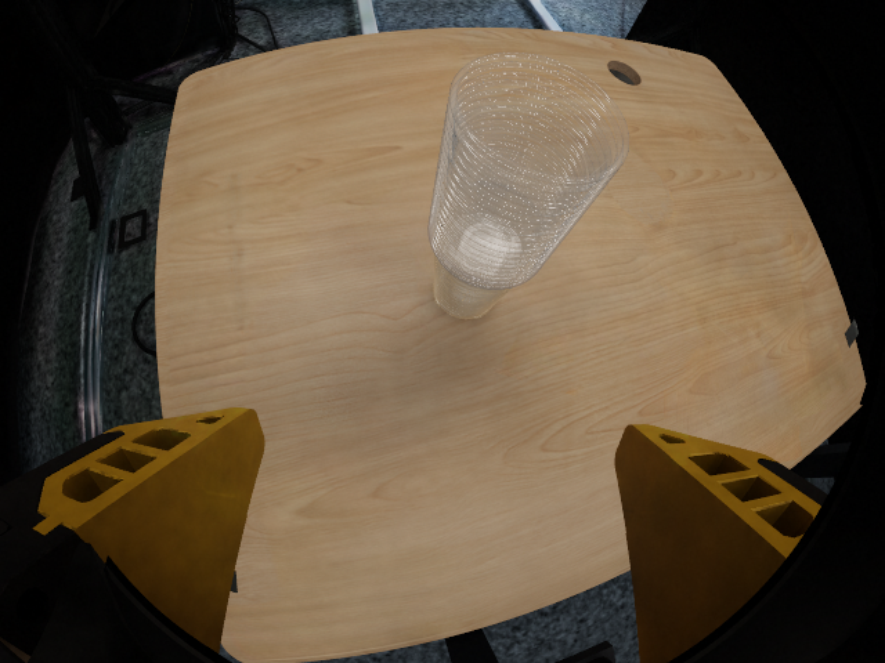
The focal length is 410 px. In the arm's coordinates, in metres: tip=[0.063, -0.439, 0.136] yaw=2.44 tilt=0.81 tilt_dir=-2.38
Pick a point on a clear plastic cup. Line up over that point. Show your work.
Clear plastic cup: pixel (445, 292)
Where the gripper would land: (411, 439)
Gap right in the picture ≈ 0.016 m
Gap up in the picture ≈ 0.093 m
Picture right, in the arm's axes = (cos(yaw), sin(yaw)) = (cos(2.44), sin(2.44)) = (-0.764, 0.645)
Picture up, in the arm's axes = (-sin(yaw), cos(yaw)) = (-0.645, -0.764)
Move = gap right * picture right + gap up * picture up = 0.016 * (-0.764, 0.645) + 0.093 * (-0.645, -0.764) = (-0.072, -0.061) m
Target = tip + move = (0.063, -0.439) + (-0.072, -0.061) = (-0.009, -0.500) m
Distance to move = sqrt((-0.072)^2 + (-0.061)^2) = 0.094 m
Lined up to begin with (within 0.02 m)? 0.094 >= 0.02, so no
